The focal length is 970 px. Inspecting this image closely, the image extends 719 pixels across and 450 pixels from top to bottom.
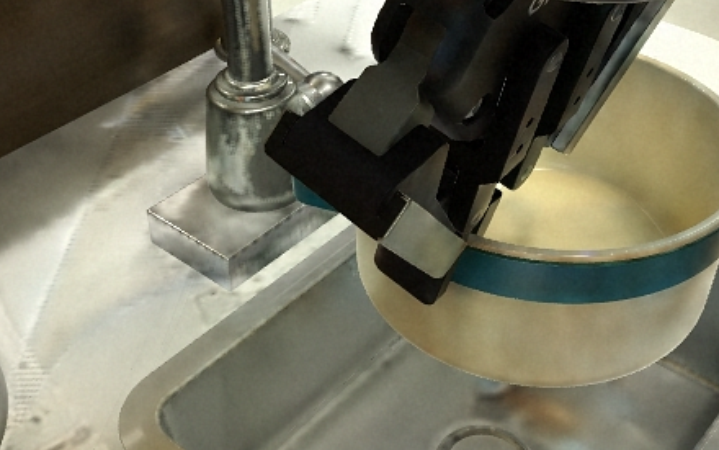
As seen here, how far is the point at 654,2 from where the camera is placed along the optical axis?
0.247 meters

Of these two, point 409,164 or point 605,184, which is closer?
point 409,164

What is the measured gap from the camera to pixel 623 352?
0.951ft

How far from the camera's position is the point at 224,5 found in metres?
0.375

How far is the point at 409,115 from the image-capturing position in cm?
18.3

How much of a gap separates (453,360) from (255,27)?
0.158 metres

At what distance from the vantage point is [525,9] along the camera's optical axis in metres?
0.186

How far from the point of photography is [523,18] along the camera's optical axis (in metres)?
0.188

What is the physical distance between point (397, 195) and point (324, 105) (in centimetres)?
2.4

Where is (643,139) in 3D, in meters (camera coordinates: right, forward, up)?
(0.102, 0.355, 0.031)

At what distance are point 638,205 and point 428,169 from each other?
0.199m

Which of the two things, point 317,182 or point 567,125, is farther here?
point 567,125

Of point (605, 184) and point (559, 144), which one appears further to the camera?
point (605, 184)

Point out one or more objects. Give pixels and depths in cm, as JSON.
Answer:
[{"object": "faucet", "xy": [252, 45], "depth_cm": 38.2}]

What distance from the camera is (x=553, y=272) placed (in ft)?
0.861

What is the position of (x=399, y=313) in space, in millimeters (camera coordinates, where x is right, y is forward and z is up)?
(12, 305, -28)

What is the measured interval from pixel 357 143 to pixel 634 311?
13.0 centimetres

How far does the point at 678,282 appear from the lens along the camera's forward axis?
0.903 ft
